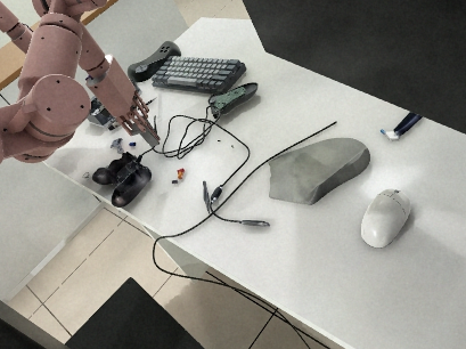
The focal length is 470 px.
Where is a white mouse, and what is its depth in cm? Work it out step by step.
Pixel: (389, 219)
Opposite edges: (368, 245), (401, 191)
Apparent size = sqrt((401 - 368)^2 + (245 - 191)^2) = 63 px
Actual size: about 9.8 cm
Depth = focal length * actual size / apparent size = 470 * 9.8 / 63 = 73.1 cm
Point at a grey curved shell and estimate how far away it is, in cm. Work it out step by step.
Pixel: (301, 183)
Opposite edges: (270, 189), (370, 153)
Apparent size = sqrt((370 - 270)^2 + (189 - 153)^2) = 106 px
Actual size: about 19.4 cm
Depth = focal length * actual size / apparent size = 470 * 19.4 / 106 = 86.0 cm
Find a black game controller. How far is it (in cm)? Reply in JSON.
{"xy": [138, 177], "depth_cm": 101.0}
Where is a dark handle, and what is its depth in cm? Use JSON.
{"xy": [395, 137], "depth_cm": 83.9}
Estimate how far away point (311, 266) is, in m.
0.721
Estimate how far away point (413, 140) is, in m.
0.827
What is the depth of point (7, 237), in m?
2.065
